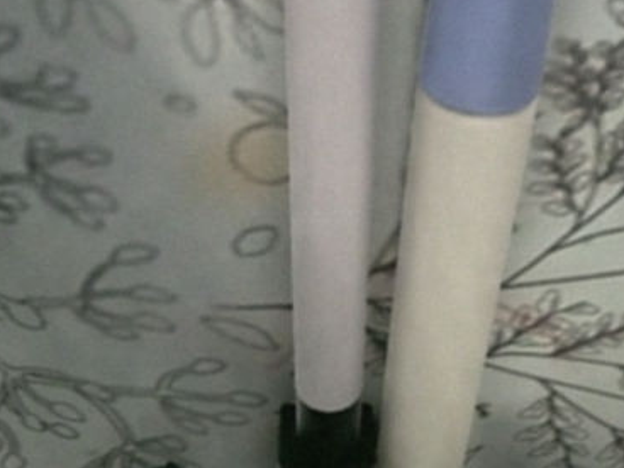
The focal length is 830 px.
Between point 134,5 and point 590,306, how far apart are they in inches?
2.81

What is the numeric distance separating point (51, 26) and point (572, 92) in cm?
5.7

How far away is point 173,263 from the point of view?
0.108m

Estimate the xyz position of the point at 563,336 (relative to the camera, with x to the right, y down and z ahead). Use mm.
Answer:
(35, 14, 117)

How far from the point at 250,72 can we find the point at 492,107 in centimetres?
2.7

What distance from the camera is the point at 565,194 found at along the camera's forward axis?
0.101m

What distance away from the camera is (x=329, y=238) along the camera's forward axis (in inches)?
3.63

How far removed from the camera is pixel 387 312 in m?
0.114

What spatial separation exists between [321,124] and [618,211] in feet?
0.140

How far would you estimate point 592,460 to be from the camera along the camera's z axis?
0.137 metres

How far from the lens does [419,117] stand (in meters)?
0.084

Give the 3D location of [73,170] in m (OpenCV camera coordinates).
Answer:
(-0.028, -0.008, 0.098)

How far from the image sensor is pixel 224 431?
13.2cm

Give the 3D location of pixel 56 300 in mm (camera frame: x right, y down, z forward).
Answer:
(-35, 9, 113)

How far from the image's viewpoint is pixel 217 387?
125 millimetres

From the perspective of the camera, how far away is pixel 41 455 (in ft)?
0.447
